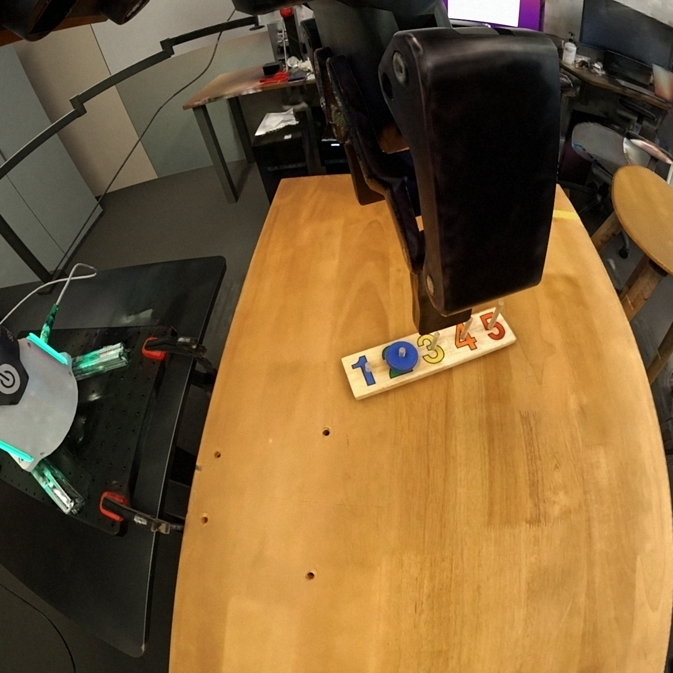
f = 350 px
Where along the depth axis is the spot at pixel (74,384), counting from the camera? Report lengths in mm. Digits only.
376
In terms of distance to the camera, which is greater: the spot at pixel (98,442) or the spot at pixel (343,82)?
spot at pixel (98,442)
distance the spot at pixel (98,442) and the spot at pixel (615,578)
Report lengths in mm. Digits only.
662
Give me the range from the camera to the spot at pixel (93,458). Report lengths in mm. Digits only.
364
Please report the distance between the lens and the spot at pixel (615,578). Report lengths in mm. Digits only.
225
